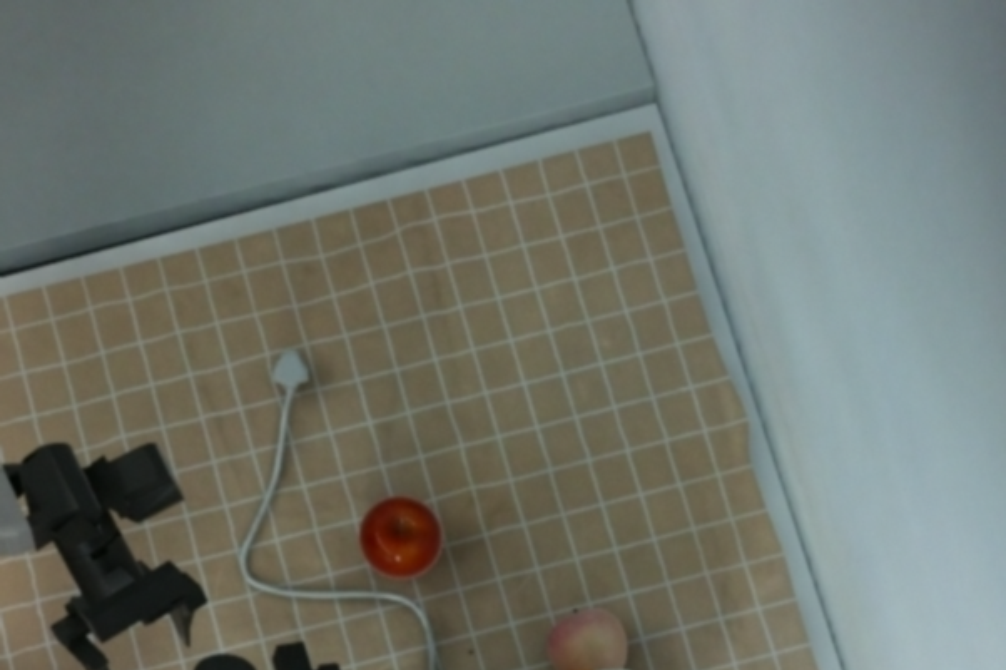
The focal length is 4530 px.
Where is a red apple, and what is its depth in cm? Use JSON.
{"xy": [388, 525], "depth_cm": 430.1}
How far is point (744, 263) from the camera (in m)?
4.293
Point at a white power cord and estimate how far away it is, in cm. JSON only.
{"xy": [289, 368], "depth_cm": 439.5}
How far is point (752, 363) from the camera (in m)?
4.400
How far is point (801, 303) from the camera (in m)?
4.042
